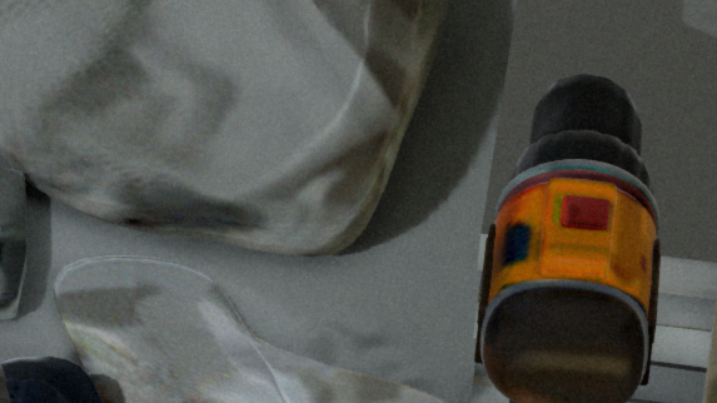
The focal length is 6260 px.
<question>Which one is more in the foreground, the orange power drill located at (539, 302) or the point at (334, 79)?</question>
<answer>The orange power drill located at (539, 302).</answer>
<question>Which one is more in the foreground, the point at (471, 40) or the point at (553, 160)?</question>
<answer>The point at (553, 160).</answer>
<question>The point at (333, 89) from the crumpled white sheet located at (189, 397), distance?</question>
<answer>Around 15 cm.</answer>
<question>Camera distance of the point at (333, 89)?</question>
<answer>Around 250 cm.</answer>
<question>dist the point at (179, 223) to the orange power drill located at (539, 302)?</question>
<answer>Around 38 cm.</answer>
